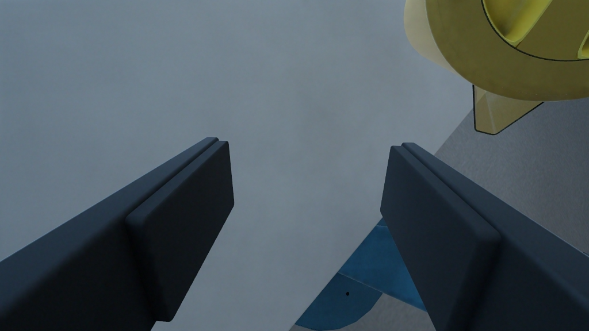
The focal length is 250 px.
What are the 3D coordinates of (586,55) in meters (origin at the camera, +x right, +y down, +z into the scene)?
(0.151, -0.057, 0.127)

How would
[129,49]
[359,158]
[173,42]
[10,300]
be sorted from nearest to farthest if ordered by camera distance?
[10,300] < [129,49] < [173,42] < [359,158]

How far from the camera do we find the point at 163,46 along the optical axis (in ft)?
1.076

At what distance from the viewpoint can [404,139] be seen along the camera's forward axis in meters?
0.458

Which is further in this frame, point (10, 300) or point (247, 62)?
point (247, 62)

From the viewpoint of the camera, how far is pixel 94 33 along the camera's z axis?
0.988ft

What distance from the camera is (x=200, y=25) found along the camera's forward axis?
13.83 inches

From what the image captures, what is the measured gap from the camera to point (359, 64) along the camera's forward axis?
448mm

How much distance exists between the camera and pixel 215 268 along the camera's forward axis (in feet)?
1.007

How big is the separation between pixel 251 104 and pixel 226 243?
19.5 centimetres

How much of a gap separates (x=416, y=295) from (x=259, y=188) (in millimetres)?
351

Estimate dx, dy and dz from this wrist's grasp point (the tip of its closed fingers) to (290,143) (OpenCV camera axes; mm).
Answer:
(-10, -36, 295)

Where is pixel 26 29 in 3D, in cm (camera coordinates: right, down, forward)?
(-30.1, -15.3, 27.7)

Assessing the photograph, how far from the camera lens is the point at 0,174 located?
9.82 inches

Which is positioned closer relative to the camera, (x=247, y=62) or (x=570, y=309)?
(x=570, y=309)

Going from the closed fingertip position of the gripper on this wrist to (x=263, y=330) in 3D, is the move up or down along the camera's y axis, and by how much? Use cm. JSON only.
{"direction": "down", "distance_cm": 20.8}

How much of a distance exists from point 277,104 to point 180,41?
156 mm

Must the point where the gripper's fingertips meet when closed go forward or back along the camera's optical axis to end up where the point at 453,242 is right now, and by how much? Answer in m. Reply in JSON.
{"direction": "back", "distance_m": 0.037}

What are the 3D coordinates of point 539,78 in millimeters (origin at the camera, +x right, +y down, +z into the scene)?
(135, -48, 136)

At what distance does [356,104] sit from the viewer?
1.412ft

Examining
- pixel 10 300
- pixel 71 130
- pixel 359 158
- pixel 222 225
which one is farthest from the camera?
pixel 359 158

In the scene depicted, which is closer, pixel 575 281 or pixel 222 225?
pixel 575 281

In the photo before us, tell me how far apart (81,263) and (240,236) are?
30.9 cm

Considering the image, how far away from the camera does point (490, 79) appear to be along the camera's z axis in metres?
0.144

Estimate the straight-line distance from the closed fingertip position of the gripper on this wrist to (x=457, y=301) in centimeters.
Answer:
4.7

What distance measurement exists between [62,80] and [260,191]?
0.262m

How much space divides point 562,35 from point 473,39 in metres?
0.038
